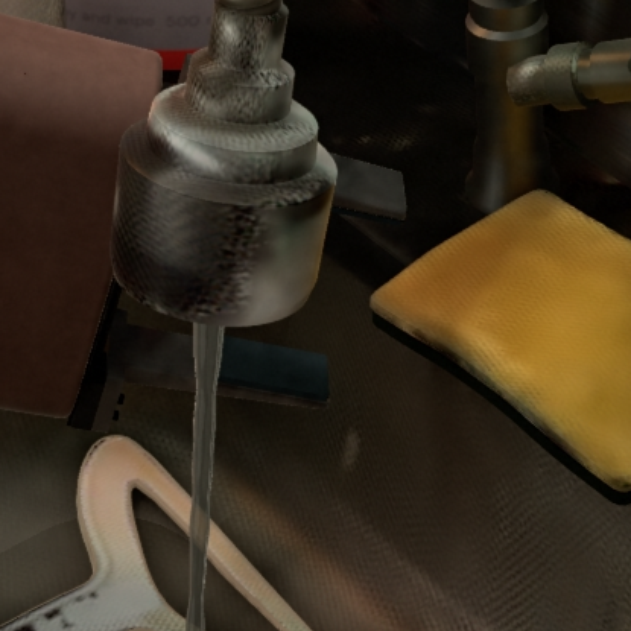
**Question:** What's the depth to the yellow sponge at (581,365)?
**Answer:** Approx. 69.5 cm.

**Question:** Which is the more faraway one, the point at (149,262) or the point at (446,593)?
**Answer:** The point at (446,593).

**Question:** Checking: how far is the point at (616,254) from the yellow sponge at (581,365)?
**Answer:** Approx. 5.8 cm.

